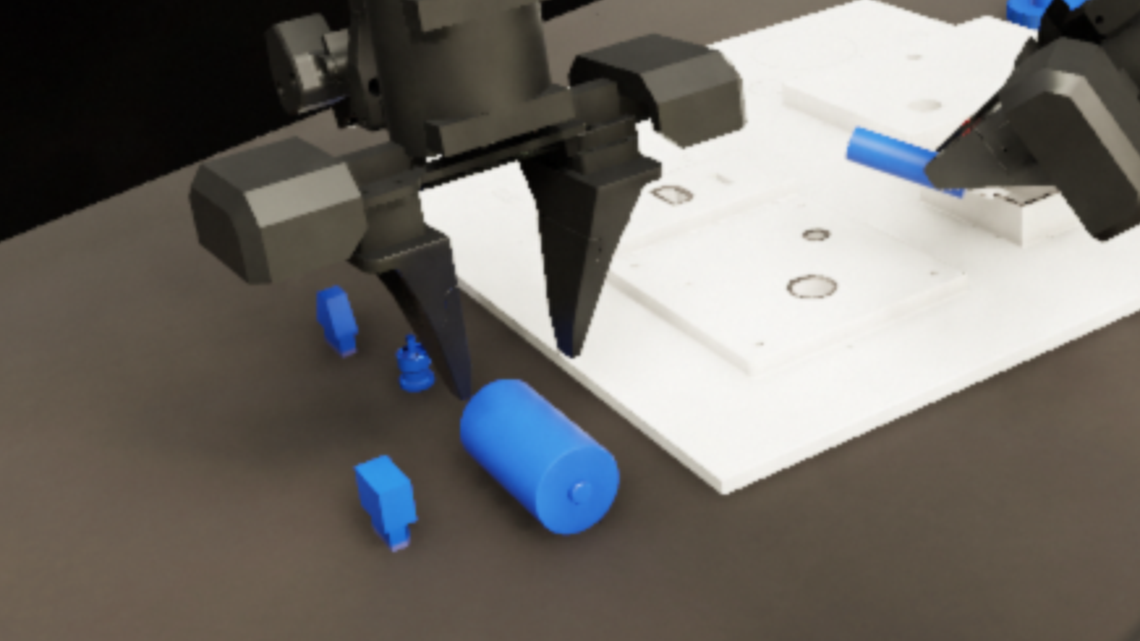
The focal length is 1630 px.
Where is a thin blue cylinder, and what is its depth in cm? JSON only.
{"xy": [858, 150], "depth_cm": 66.4}
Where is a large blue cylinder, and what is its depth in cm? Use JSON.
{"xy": [513, 433], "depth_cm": 57.0}
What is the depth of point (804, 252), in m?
0.71
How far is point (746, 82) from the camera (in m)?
0.93
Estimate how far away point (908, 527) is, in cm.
54.7
